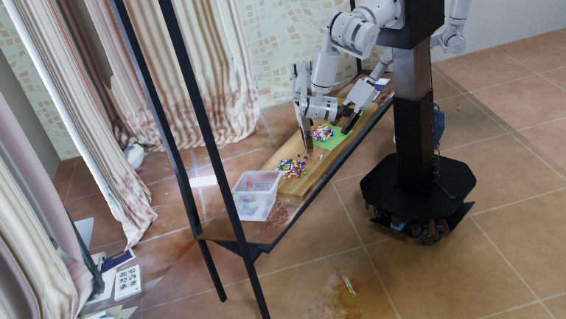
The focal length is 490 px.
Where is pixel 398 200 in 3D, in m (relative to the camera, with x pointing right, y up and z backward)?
(0.578, -0.205, -2.472)

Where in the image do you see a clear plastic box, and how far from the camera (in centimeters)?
[260,203], 219.1 centimeters

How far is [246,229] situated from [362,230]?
79.8cm

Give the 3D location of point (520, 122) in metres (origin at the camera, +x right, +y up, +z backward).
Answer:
(1.569, 0.241, -3.256)

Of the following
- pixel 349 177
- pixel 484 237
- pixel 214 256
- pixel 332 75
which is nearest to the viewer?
pixel 332 75

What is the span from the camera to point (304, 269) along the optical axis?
100.84 inches

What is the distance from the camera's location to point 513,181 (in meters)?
2.813

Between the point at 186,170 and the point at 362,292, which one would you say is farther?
the point at 186,170

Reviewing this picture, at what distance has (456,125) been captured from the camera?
132.50 inches

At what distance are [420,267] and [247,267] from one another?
91.9 cm

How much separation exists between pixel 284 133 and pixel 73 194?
1596 mm

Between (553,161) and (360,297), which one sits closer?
(360,297)

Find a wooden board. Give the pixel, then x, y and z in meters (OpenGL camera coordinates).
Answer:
(315, 172), at (0.157, -0.063, -2.422)

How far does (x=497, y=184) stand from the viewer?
281.8cm

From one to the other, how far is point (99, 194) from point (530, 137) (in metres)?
2.906

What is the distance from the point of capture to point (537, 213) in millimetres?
2582

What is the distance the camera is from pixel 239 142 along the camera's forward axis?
146.10 inches

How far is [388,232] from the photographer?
8.758 feet

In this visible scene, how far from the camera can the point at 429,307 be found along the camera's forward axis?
2.237 meters
